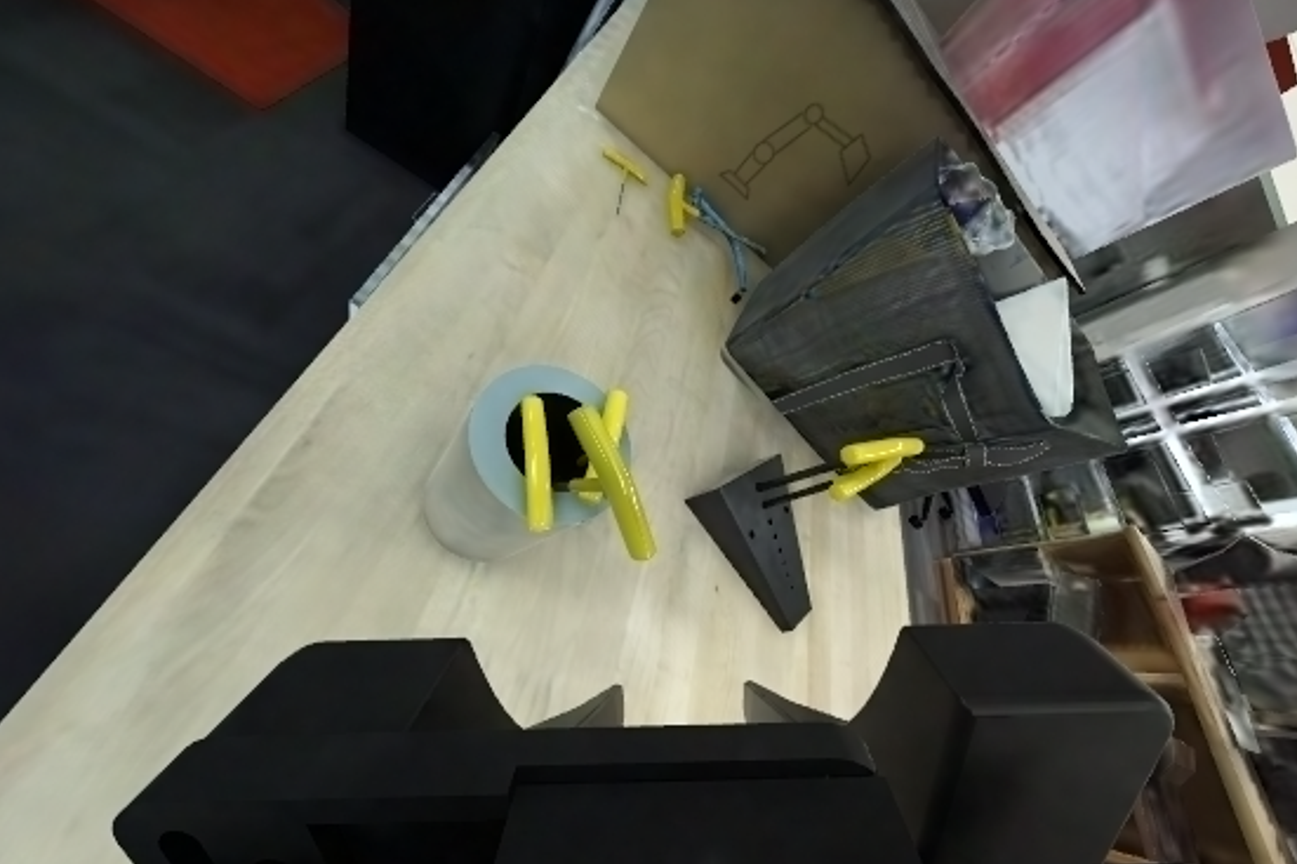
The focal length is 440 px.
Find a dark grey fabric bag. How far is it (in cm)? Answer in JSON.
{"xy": [850, 361], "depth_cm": 54.5}
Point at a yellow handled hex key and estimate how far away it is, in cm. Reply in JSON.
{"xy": [540, 460], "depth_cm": 23.5}
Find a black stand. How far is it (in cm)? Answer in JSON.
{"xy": [761, 533], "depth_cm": 50.7}
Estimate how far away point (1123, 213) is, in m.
0.712
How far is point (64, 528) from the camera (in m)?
0.783
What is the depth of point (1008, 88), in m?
0.625
